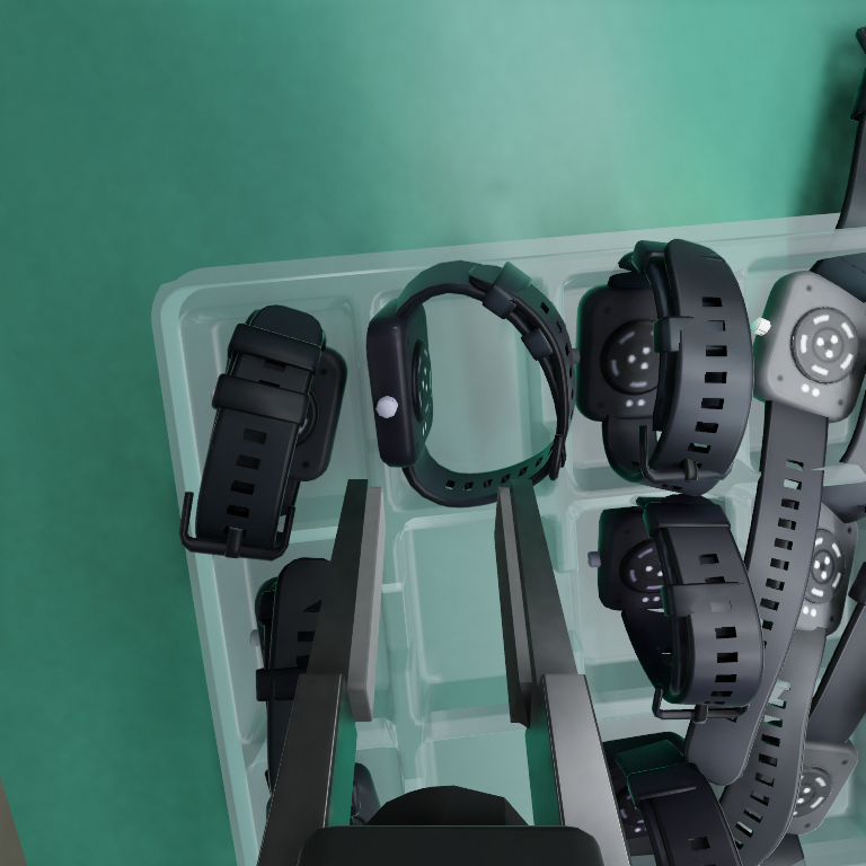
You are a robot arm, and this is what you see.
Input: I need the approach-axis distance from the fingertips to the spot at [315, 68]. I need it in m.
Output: About 0.13 m along the axis.
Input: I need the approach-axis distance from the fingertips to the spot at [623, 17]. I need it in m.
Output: About 0.15 m along the axis.
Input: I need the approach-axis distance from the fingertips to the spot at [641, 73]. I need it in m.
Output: About 0.14 m along the axis.
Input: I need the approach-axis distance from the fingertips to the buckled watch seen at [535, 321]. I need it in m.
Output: About 0.05 m along the axis.
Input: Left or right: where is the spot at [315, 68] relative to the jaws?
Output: Left.
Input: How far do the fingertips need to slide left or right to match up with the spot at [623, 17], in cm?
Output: Roughly 6 cm to the right.
